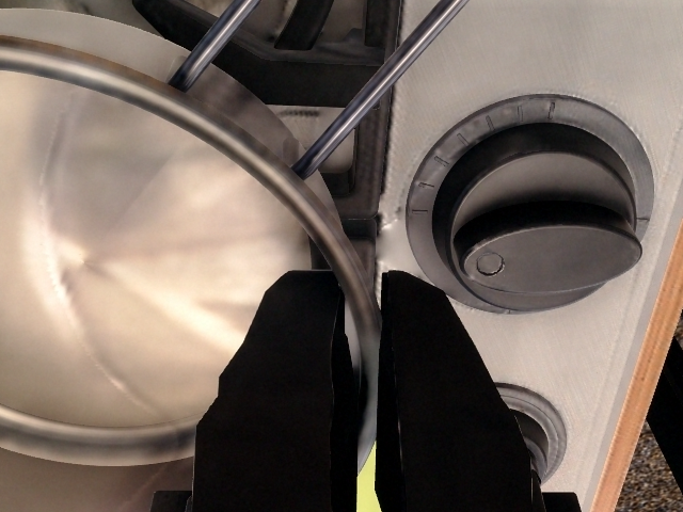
the depth at the spot at pixel (286, 418)? -> About 3.5 inches from the camera.
the depth at the stove knob at (539, 253)? -> About 7.0 inches from the camera.
the depth at the spot at pixel (157, 506)? -> About 3.4 inches from the camera.
the depth at the spot at pixel (68, 189)? -> About 5.1 inches from the camera.
